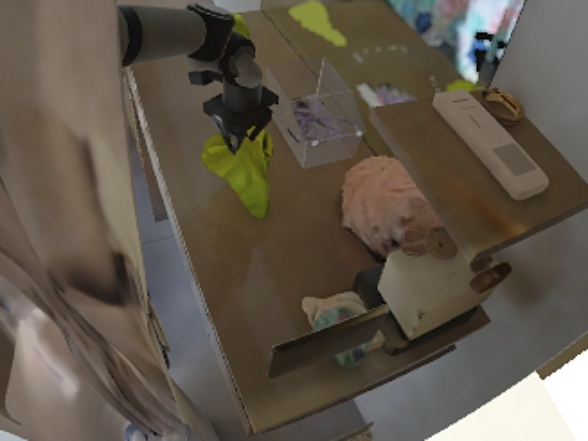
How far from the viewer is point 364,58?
2.748 feet

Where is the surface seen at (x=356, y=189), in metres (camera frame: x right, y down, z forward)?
(0.100, -0.048, 0.736)

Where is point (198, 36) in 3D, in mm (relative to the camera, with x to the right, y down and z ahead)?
(-105, -202, 482)

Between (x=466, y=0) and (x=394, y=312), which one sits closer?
(x=466, y=0)

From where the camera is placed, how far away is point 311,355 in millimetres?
430

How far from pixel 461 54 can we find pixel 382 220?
0.269 metres

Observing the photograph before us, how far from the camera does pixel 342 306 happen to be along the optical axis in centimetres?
67.6

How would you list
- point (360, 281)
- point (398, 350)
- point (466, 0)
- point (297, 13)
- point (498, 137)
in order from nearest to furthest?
point (498, 137)
point (466, 0)
point (398, 350)
point (360, 281)
point (297, 13)

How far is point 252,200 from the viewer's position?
0.743 metres

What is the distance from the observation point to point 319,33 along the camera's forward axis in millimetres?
967

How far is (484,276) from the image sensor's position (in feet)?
1.889

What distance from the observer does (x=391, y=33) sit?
0.737 meters

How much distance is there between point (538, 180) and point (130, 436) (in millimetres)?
1273

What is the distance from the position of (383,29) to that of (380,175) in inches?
10.10

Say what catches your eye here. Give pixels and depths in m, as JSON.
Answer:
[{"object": "white remote control", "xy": [479, 137], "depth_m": 0.464}, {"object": "dark flat tray", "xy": [391, 335], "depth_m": 0.634}, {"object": "clear plastic box", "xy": [338, 114], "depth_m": 0.824}, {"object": "white box", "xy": [432, 292], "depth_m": 0.589}, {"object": "green cloth", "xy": [240, 171], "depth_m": 0.745}, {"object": "dark rectangular slab", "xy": [351, 328], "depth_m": 0.414}]

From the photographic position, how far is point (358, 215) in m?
0.727

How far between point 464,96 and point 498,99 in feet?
0.216

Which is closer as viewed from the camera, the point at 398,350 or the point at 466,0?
the point at 466,0
